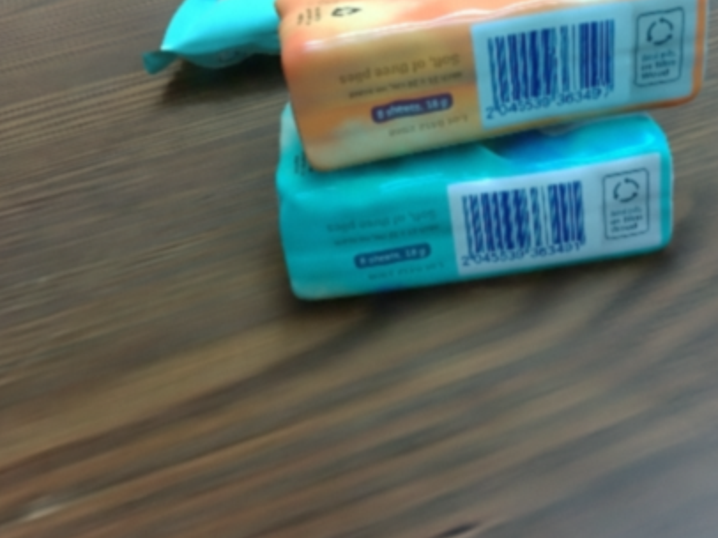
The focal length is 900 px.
Prompt: please estimate depth for pixel (236,432)
Answer in centimetres.
Response: 15.0

Prompt: Estimate the camera's range to the orange tissue pack at pixel (363,71). Answer in centimetres.
Response: 14.6

Prompt: Camera-to-pixel (52,535) range in centimetres?
Response: 14.0

Prompt: Depth estimate for pixel (326,167), please. Answer in centimetres.
Response: 15.6

Prompt: Is the gap between the camera and pixel (342,344) smaller than 40 centimeters? (yes/no)
Response: Yes

